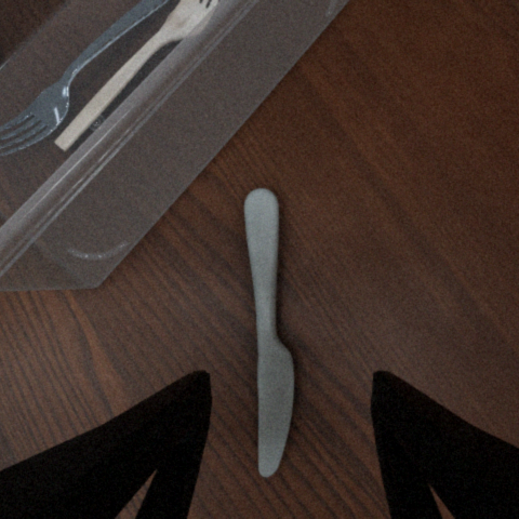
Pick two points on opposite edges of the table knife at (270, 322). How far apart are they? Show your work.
Physical size ≈ 16.7 cm
Edges: (263, 188), (278, 466)
Size in pixels = √((278 - 263)² + (466 - 188)²) = 278 px
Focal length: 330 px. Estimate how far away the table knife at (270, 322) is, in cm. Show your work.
Depth = focal length · physical size / size in pixels = 330 · 16.7 / 278 = 19.8 cm
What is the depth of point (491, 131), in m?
0.227
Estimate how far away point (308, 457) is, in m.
0.194
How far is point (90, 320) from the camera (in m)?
0.203
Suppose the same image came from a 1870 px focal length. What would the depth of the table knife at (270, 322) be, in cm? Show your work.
Depth = focal length · physical size / size in pixels = 1870 · 16.7 / 278 = 112.3 cm
